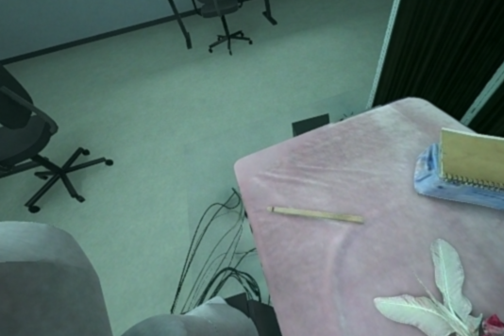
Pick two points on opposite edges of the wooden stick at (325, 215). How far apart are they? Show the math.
Real span ≈ 23.4 cm
Edge pixels: (267, 209), (364, 220)
Apparent span = √((364 − 267)² + (220 − 209)²) = 98 px
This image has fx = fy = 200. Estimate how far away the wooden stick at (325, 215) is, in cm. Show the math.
Depth = focal length × real span / apparent span = 200 × 23.4 / 98 = 47.8 cm
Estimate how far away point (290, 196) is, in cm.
54.3
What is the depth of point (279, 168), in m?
0.60
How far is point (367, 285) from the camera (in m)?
0.40
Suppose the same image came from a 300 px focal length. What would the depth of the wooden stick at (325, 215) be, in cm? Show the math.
Depth = focal length × real span / apparent span = 300 × 23.4 / 98 = 71.6 cm
